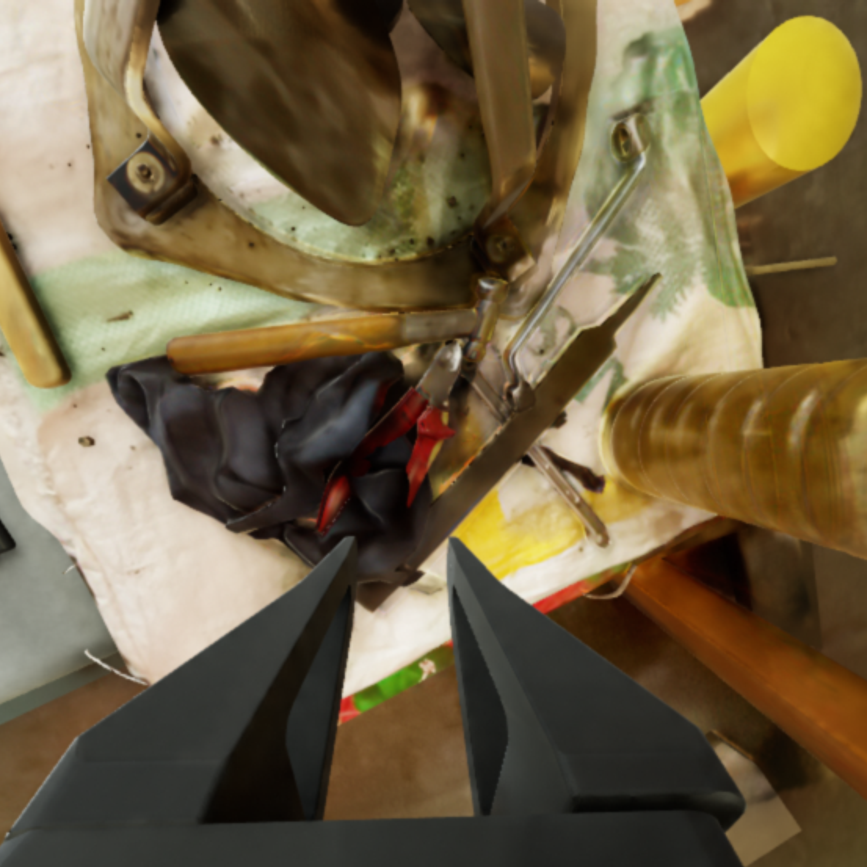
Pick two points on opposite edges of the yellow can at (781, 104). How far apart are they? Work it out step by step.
True span ~ 14.1 cm
Endpoints: (754, 49), (814, 169)
Span in the image = sqrt((814 - 754)**2 + (169 - 49)**2) = 134 px
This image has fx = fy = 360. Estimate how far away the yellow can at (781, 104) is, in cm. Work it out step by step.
Distance = focal length * true span / span in the image = 360 * 14.1 / 134 = 37.9 cm
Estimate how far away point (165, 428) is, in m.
0.21
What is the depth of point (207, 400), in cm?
21.2
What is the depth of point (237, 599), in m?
0.24
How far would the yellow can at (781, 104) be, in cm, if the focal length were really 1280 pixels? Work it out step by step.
Distance = focal length * true span / span in the image = 1280 * 14.1 / 134 = 134.7 cm
